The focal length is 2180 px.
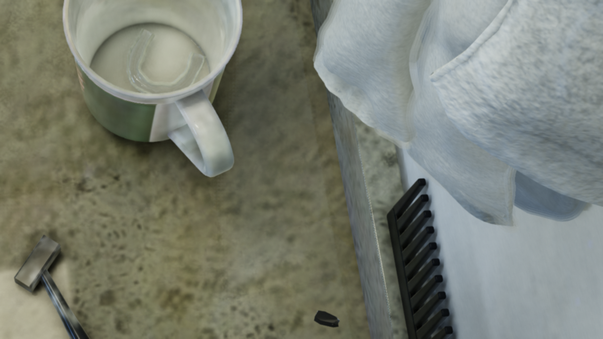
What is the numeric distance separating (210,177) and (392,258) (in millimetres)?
136

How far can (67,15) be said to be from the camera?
3.654 feet

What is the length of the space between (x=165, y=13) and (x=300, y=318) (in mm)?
186

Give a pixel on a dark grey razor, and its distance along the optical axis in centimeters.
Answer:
(39, 254), 117.5 centimeters

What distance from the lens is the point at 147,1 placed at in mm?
1197

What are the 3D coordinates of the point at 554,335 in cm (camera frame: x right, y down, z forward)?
(9.8, 6.4, 84.4)

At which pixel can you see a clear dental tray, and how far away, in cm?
[135, 62], 120.9 cm

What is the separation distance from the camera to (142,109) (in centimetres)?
113.5

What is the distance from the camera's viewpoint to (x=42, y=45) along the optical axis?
4.012ft

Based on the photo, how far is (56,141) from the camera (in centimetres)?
120.7

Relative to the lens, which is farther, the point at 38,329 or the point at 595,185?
the point at 38,329

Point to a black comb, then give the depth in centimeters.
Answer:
[409, 299], 110.3 centimeters

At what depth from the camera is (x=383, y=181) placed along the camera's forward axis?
1134 mm

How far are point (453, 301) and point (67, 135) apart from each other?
27.0 centimetres

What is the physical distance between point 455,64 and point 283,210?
22.36 inches

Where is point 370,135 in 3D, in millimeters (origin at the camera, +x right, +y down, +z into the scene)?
(36, -18, 1141)

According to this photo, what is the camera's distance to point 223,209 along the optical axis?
1202 mm

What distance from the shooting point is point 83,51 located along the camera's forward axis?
3.864ft

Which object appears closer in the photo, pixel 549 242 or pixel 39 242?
pixel 549 242

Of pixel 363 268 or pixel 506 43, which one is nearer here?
pixel 506 43
